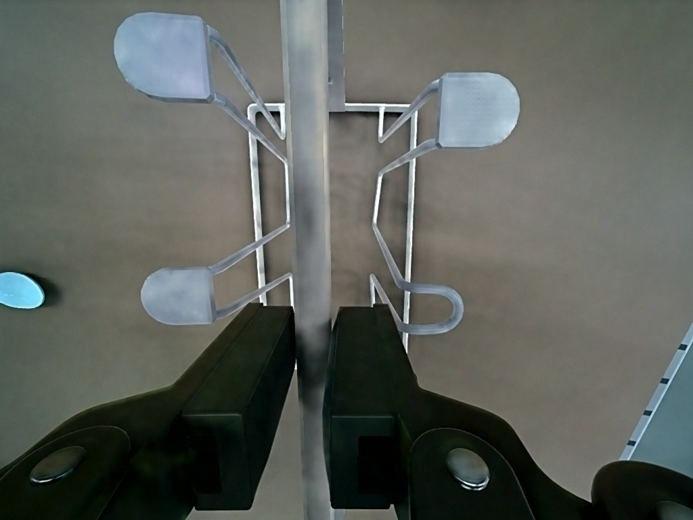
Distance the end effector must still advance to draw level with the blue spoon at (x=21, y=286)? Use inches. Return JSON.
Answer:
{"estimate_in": 6}
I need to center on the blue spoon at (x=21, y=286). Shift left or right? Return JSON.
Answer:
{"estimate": "left"}
